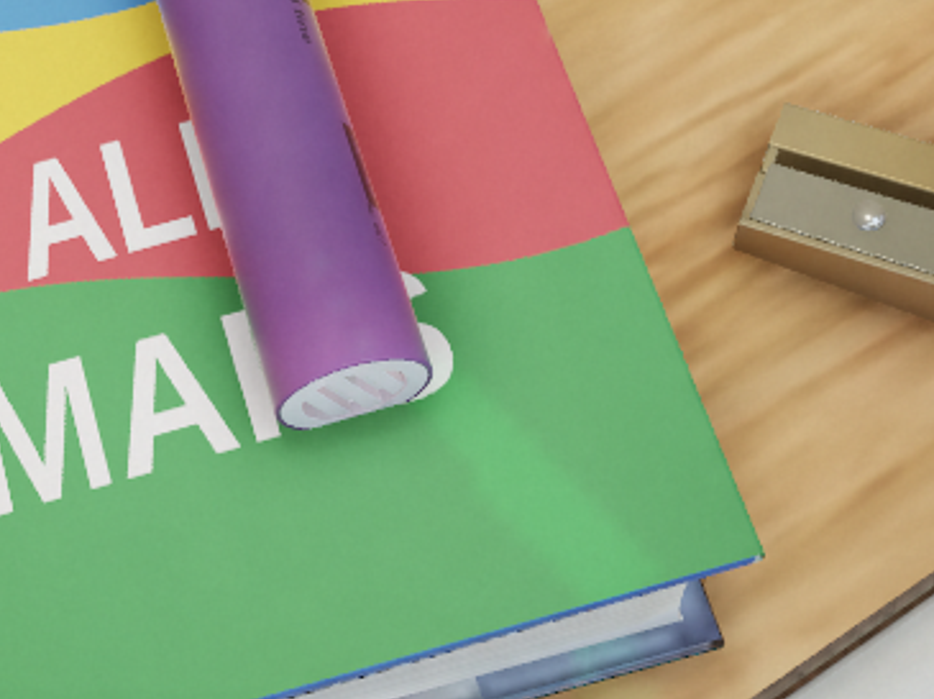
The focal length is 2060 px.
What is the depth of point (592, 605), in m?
0.22
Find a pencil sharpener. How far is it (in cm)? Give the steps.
Position in the image: (914, 203)
Opposite edges: (847, 288), (898, 135)
Size in the image = √((898 − 847)² + (288 − 135)²) = 161 px
Physical size ≈ 2.1 cm
Depth = focal length × physical size / size in the image = 2060 × 2.1 / 161 = 26.9 cm
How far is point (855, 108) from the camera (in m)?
0.28
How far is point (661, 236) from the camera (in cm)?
27.6
